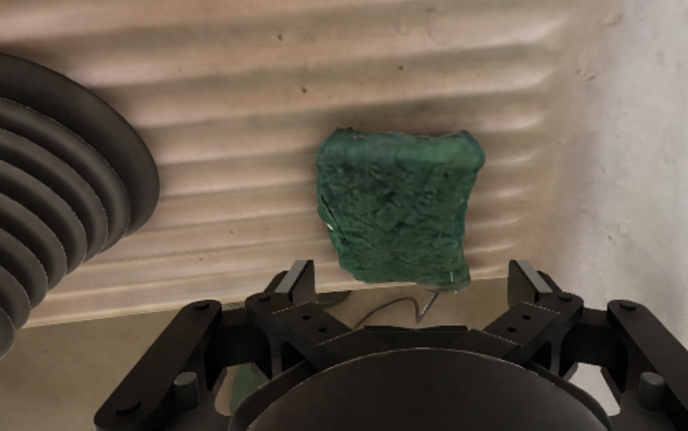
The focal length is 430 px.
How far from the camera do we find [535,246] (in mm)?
255

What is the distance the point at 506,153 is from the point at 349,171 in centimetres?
8.0

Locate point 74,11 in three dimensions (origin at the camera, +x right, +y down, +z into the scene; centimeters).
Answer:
(-10.2, -7.9, 17.9)

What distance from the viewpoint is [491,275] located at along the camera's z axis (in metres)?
0.277

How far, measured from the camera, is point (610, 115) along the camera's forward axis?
0.180 metres

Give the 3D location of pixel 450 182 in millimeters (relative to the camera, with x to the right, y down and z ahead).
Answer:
(48, -15, 184)

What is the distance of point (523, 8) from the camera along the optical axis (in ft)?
0.527

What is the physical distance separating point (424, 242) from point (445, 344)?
0.109m

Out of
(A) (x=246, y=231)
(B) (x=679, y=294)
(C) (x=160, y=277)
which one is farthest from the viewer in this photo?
(C) (x=160, y=277)

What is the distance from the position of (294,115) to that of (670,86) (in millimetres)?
155

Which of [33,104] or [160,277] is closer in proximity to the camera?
[33,104]

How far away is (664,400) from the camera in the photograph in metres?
0.093

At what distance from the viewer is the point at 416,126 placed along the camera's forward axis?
0.201 metres

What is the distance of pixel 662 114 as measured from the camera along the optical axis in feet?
0.501

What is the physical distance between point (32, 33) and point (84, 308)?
184 mm

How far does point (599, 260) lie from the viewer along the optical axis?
0.220 meters

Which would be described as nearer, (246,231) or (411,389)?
(411,389)

